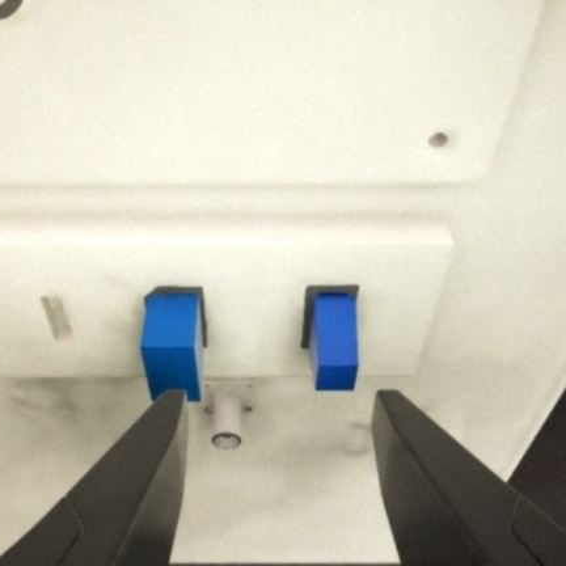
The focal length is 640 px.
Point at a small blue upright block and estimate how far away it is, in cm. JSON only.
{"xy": [329, 338], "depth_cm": 14.3}
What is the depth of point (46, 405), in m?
0.199
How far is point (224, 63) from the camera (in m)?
0.107
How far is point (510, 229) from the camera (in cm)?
14.6
